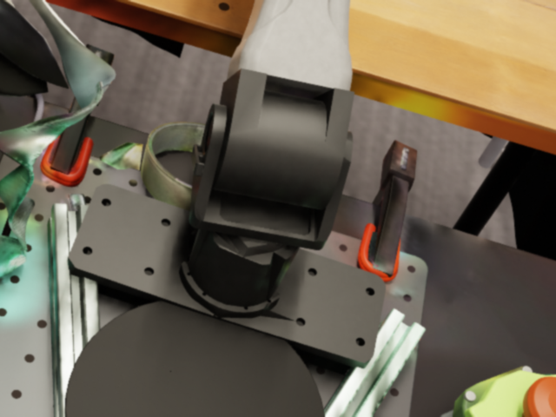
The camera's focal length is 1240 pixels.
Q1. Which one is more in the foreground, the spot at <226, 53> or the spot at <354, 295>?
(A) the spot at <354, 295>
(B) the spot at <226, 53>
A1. (A)

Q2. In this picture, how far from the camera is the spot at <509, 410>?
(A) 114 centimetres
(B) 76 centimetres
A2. (B)

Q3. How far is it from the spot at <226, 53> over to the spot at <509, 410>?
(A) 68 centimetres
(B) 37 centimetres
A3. (B)

